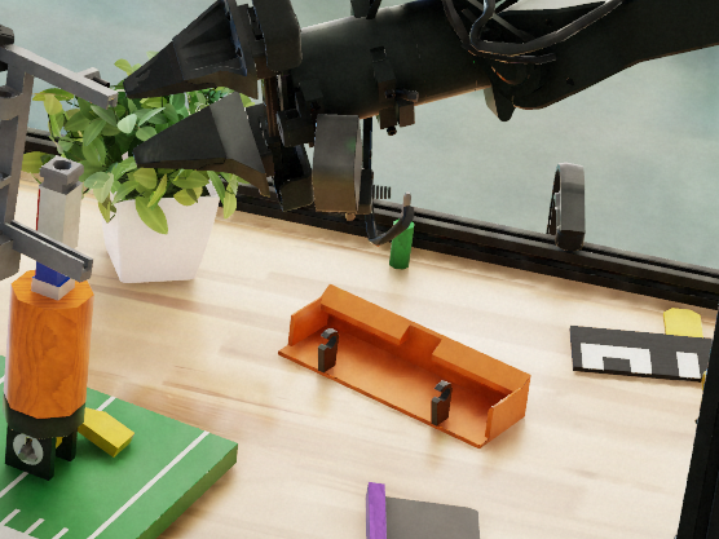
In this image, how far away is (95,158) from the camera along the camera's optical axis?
7.209 feet

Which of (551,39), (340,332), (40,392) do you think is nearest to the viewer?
(551,39)

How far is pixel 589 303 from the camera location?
231.3 centimetres

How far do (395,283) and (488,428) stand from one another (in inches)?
7.43

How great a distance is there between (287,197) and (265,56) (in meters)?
0.137

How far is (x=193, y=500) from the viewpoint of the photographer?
2.060 meters

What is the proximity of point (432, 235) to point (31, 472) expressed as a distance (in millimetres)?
412

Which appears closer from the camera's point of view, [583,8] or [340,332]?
[583,8]

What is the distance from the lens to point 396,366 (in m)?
2.214

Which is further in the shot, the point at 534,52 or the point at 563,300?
the point at 563,300

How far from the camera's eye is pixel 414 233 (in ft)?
7.719

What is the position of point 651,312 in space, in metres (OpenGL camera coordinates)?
(0.189, -0.028, -2.312)

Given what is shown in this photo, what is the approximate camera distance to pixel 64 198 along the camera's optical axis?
1.957 metres

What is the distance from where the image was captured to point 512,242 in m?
2.332

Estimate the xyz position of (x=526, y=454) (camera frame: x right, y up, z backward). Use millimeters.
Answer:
(101, -111, -2149)

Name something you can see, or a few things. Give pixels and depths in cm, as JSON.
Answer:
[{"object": "black rectangular board", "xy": [667, 361], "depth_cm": 225.1}, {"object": "orange tray", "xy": [331, 332], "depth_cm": 218.8}]

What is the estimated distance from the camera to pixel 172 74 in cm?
192.3

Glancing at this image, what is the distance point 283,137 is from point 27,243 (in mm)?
155
